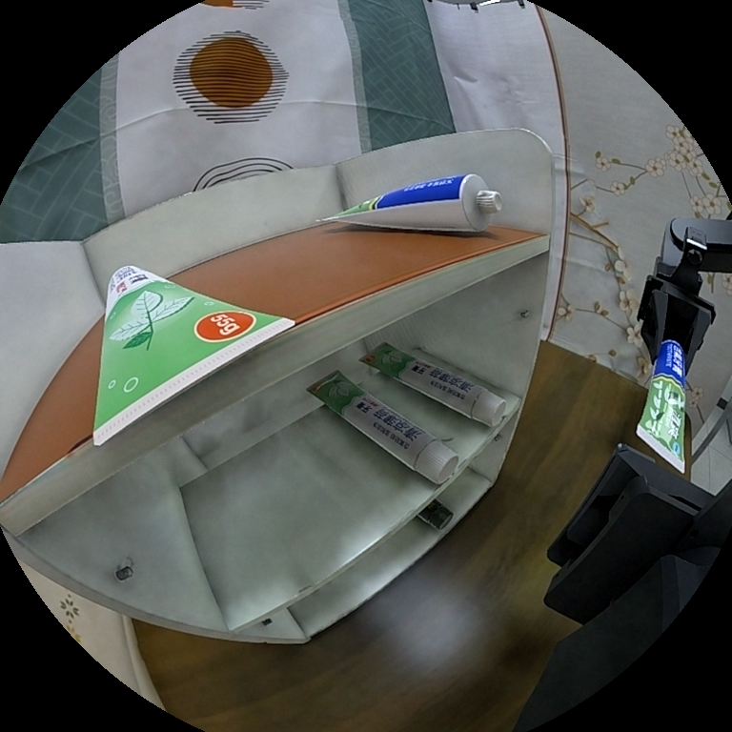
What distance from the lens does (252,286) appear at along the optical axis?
10.4 centimetres

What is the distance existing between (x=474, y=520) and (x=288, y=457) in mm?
249

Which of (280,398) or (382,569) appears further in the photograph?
(280,398)

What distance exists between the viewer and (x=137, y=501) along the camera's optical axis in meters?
0.113

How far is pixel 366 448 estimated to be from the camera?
0.218 metres

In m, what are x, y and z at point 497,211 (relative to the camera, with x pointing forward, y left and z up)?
(0.122, -0.071, 0.084)

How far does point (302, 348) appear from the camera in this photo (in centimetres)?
6.7

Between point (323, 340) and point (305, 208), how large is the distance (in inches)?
11.25

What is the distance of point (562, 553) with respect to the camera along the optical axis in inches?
3.37

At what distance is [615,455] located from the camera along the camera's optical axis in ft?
0.239

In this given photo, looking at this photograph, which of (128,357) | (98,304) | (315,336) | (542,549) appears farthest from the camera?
(542,549)

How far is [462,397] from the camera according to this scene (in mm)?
216

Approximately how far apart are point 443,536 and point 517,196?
356mm

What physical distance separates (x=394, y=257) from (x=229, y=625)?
0.229m

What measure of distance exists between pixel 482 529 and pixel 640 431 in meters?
0.236

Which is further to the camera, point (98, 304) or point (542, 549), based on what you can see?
point (542, 549)

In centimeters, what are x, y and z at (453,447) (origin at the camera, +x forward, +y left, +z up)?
(20.5, -6.9, -6.5)

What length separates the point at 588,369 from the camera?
1.582ft

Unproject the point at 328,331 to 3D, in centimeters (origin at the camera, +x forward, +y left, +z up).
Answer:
(7.0, 1.0, 0.9)

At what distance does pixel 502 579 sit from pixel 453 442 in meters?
0.205

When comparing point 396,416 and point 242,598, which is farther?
point 396,416

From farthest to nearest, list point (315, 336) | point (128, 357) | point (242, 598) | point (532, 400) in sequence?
point (532, 400)
point (242, 598)
point (315, 336)
point (128, 357)

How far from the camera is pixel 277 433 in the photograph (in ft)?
0.798
